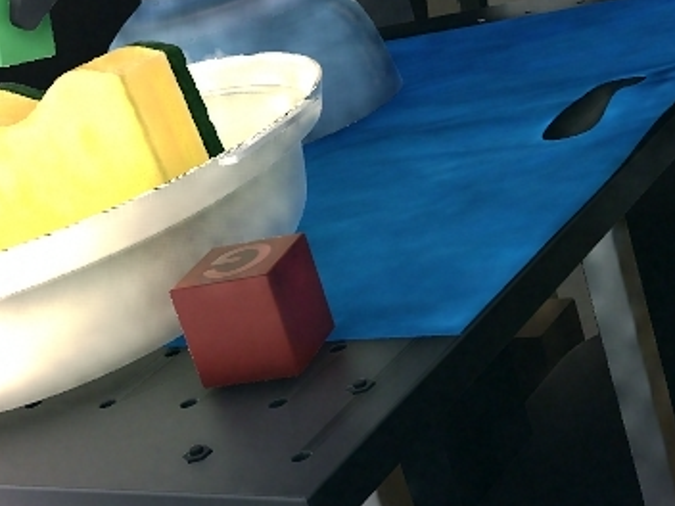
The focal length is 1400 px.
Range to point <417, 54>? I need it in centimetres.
71.7

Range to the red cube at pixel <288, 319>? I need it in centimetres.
36.1

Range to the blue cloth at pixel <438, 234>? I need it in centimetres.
43.7

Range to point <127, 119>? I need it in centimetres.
40.9

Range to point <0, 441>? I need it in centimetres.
38.6

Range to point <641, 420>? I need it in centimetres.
70.3

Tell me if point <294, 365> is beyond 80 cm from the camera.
nope

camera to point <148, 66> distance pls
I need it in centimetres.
41.3

